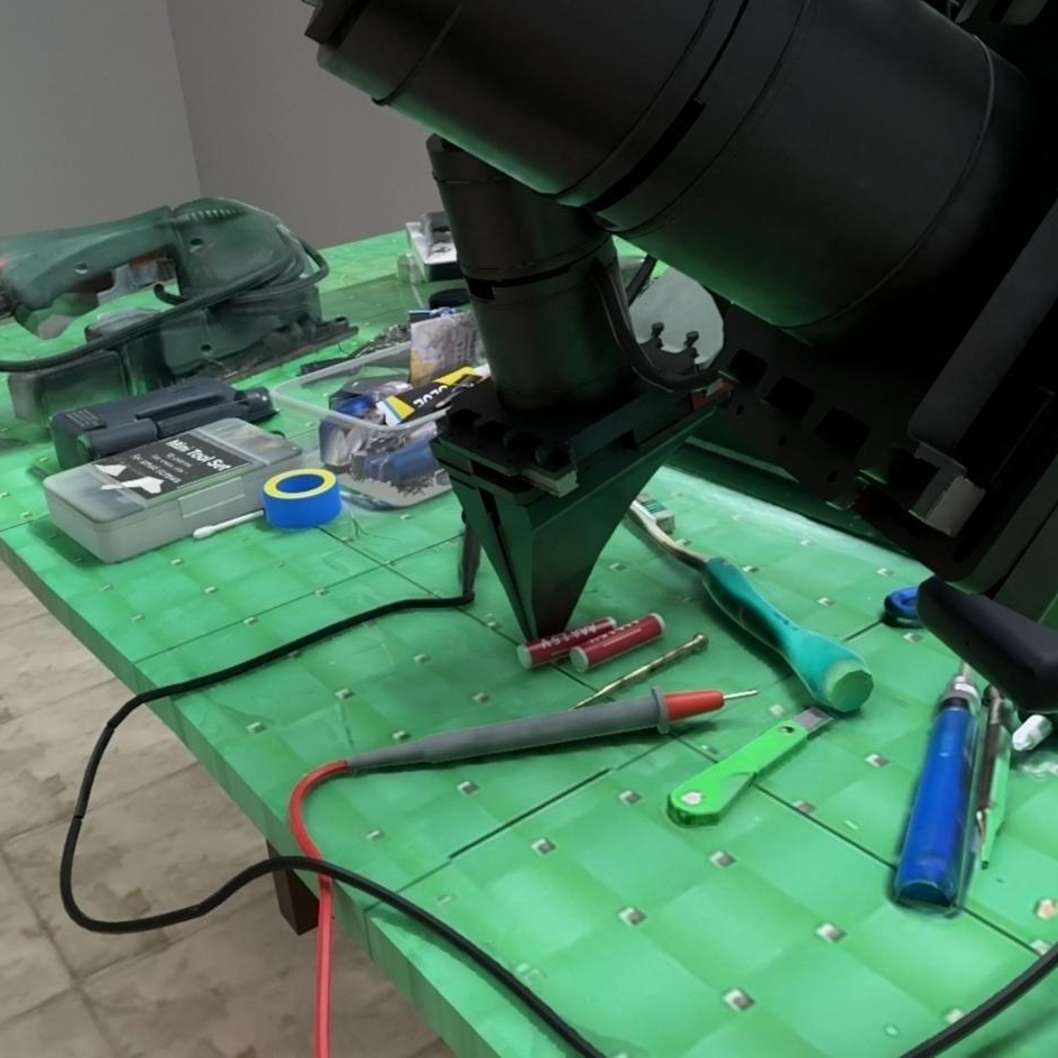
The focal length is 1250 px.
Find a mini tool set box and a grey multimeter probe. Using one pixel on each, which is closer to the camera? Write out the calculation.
Mini tool set box: at (207, 462), depth: about 69.6 cm
Grey multimeter probe: at (540, 733), depth: about 45.3 cm
Compare the depths: 45.3 < 69.6
Closer: grey multimeter probe
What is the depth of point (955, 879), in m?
0.368
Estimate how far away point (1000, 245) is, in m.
0.198
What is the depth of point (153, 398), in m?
0.812
